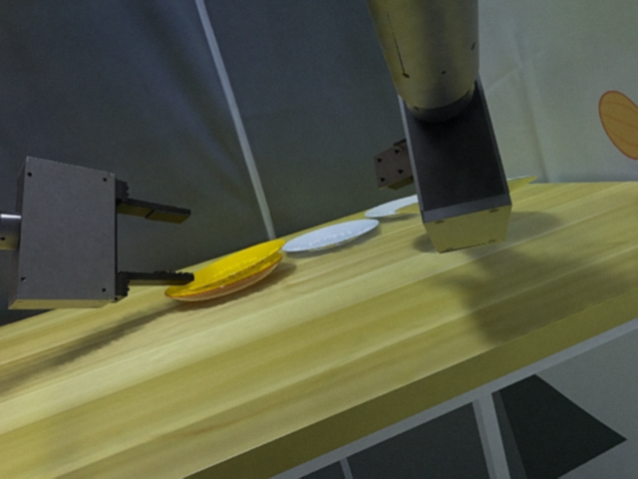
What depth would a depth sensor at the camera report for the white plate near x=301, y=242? 25.4in.
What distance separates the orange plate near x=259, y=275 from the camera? 19.0in.
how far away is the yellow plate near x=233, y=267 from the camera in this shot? 21.5in.
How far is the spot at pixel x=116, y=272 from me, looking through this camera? 17.8in.
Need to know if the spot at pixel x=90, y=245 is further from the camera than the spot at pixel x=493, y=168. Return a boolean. True
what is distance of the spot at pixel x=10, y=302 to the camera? 15.8in.
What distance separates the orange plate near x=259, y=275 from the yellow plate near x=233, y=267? 2.9in.
